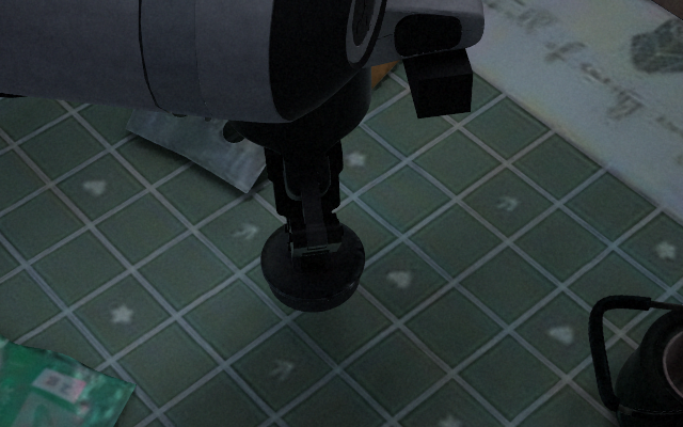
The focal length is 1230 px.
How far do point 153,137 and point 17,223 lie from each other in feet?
0.361

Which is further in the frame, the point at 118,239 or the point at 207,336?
the point at 118,239

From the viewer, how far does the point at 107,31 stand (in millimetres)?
414

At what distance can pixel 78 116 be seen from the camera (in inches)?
34.99

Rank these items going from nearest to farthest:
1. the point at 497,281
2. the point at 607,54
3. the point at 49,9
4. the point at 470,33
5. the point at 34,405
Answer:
1. the point at 49,9
2. the point at 470,33
3. the point at 34,405
4. the point at 497,281
5. the point at 607,54

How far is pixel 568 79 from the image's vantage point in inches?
35.67

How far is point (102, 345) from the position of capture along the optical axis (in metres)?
0.763

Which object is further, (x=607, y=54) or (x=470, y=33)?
(x=607, y=54)

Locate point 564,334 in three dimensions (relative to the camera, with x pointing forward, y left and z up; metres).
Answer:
(0.763, -0.138, -0.075)

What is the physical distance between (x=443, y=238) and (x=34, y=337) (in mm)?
269

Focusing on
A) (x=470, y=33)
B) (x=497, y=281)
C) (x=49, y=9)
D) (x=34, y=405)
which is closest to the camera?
(x=49, y=9)

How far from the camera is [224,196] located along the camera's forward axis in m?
0.838

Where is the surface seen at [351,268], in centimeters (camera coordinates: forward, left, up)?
(71.0, -0.6, -3.2)

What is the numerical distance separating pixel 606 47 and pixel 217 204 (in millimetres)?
321

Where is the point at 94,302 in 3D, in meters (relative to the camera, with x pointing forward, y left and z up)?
(0.784, 0.157, -0.057)

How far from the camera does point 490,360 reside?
0.752m

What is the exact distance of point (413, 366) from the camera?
2.460 ft

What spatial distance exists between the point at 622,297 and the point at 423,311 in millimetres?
135

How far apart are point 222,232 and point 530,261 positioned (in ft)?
0.667

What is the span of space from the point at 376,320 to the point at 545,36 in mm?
292

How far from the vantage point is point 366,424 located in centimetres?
72.5

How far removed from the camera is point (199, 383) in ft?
2.441

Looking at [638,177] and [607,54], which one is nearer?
[638,177]
